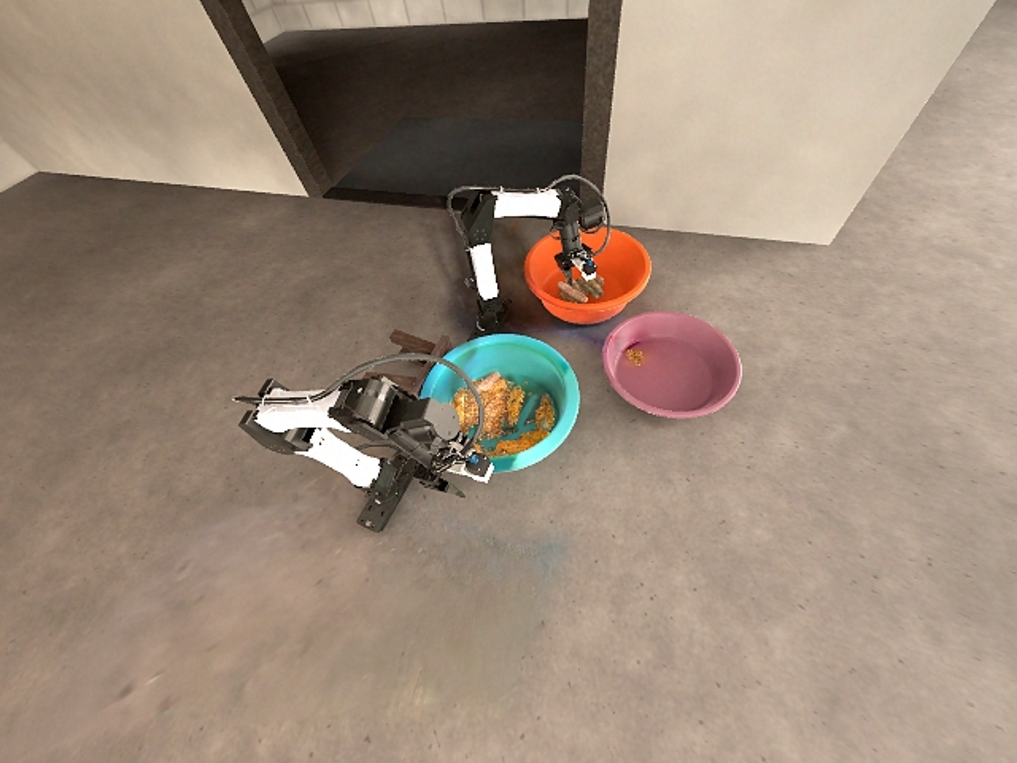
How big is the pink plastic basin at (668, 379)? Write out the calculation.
True size ~ 36.7 cm
Opposite edges: (602, 364), (740, 364)
Size in the image = 740 - 602 = 138 px
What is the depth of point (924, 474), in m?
0.919
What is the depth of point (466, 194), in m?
1.819
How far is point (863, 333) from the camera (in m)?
1.159
